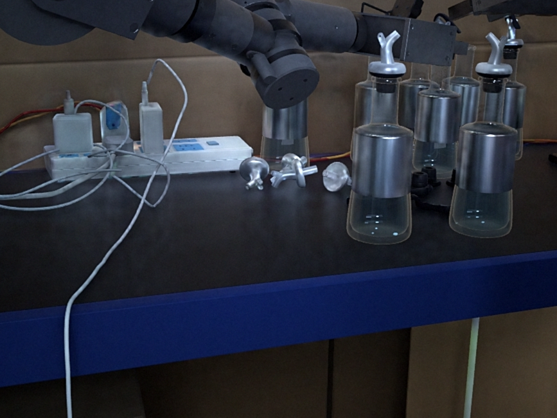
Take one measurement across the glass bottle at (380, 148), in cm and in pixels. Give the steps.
True size ≈ 15.3 cm
Endpoints: (378, 244), (382, 78)
Apparent size = sqrt((382 - 378)^2 + (244 - 78)^2) = 166 px
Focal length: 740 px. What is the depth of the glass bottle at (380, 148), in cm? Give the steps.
Depth = focal length * true size / apparent size = 740 * 15.3 / 166 = 68.2 cm
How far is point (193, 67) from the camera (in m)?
0.944
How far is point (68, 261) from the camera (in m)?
0.628
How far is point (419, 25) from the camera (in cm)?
76.1
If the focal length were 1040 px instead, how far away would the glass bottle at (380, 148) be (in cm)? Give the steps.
Depth = focal length * true size / apparent size = 1040 * 15.3 / 166 = 95.9 cm
